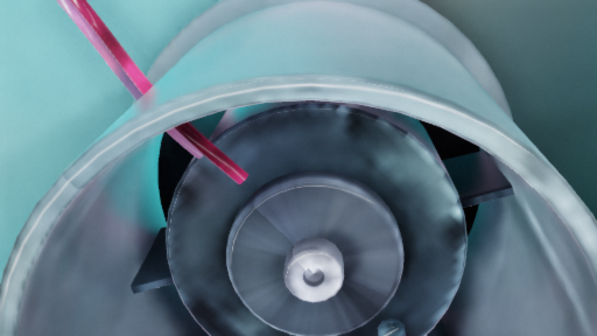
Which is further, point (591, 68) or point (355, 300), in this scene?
point (591, 68)

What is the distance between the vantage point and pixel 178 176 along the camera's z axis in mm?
106

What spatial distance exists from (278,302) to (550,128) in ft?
0.167

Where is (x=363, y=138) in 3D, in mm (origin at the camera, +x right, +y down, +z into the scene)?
(7, -3, 75)

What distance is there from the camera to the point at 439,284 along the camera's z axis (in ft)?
0.264

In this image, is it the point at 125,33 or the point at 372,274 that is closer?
the point at 372,274

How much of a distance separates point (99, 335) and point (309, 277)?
2.4cm

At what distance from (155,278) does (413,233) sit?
0.107ft

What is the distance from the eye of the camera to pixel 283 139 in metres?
0.075

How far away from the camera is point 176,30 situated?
0.325ft

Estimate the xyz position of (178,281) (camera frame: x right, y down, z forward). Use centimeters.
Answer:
(-1.4, 1.4, 8.2)

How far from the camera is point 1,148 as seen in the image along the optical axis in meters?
0.106

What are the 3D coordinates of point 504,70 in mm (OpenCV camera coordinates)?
(30, -14, 99)

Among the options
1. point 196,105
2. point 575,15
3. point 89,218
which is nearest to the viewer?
point 196,105

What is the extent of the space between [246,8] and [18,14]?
0.035m

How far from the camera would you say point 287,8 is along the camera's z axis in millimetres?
85

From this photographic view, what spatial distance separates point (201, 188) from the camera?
0.255ft

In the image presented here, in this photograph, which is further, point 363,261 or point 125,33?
point 125,33

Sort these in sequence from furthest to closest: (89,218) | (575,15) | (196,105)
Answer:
(575,15) > (89,218) > (196,105)

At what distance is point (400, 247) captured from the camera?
0.250 feet

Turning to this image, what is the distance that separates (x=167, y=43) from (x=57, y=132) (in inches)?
0.89

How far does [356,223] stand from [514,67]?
4.0cm

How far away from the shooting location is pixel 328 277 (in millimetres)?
74
